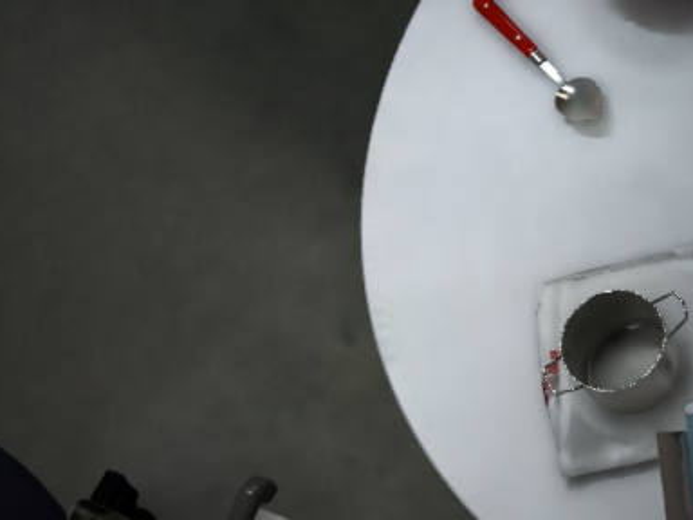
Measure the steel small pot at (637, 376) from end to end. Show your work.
Actual size ≈ 10.3 cm
Edges: (607, 411), (623, 290)
Size in pixels = √((623 - 607)² + (411 - 290)²) = 122 px
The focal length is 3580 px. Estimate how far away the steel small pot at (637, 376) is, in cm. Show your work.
Depth = focal length × actual size / size in pixels = 3580 × 10.3 / 122 = 302.2 cm
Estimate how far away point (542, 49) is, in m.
3.233
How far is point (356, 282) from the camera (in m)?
4.077
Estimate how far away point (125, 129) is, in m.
4.274
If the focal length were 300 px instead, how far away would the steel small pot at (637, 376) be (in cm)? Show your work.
Depth = focal length × actual size / size in pixels = 300 × 10.3 / 122 = 25.3 cm
